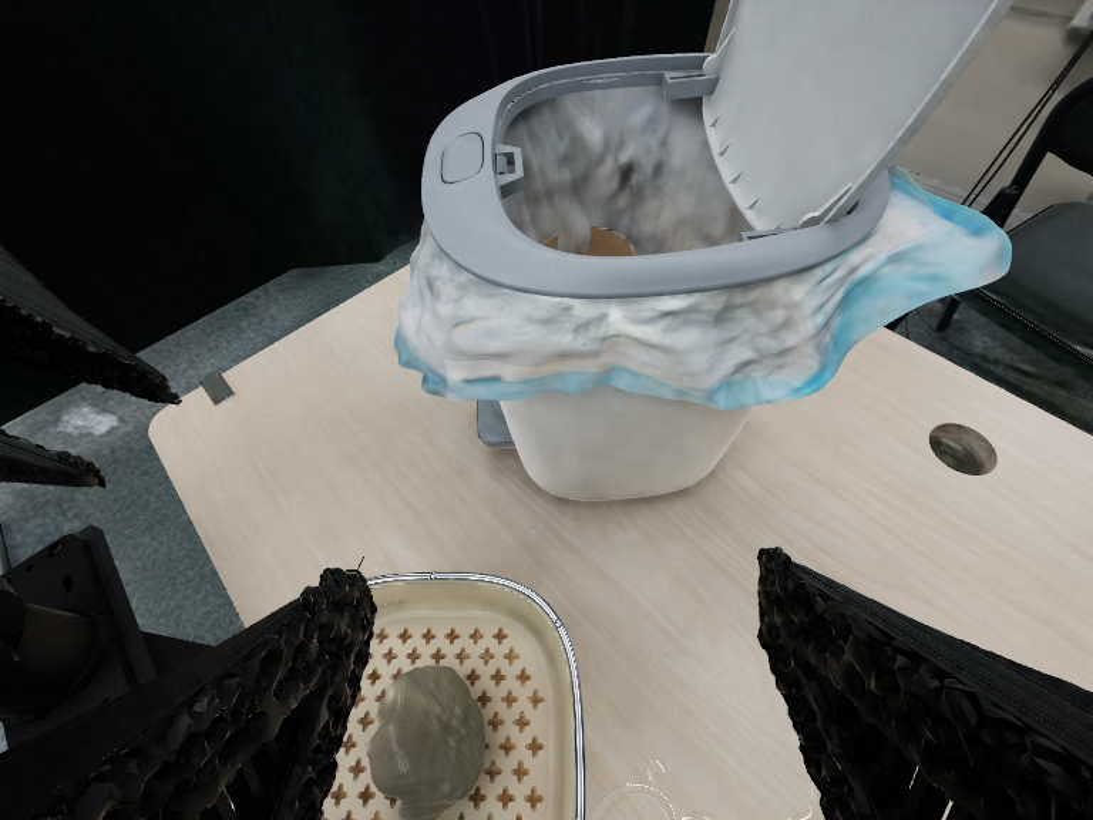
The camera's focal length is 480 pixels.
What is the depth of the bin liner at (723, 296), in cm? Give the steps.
True span ≈ 25.7 cm
Edges: (395, 335), (1010, 263)
Apparent span = √((1010 − 395)² + (335 − 263)²) = 619 px
Distance = focal length × true span / apparent span = 480 × 25.7 / 619 = 19.9 cm
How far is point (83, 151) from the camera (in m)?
1.082
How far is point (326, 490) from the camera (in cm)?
41.5
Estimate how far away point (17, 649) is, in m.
0.282
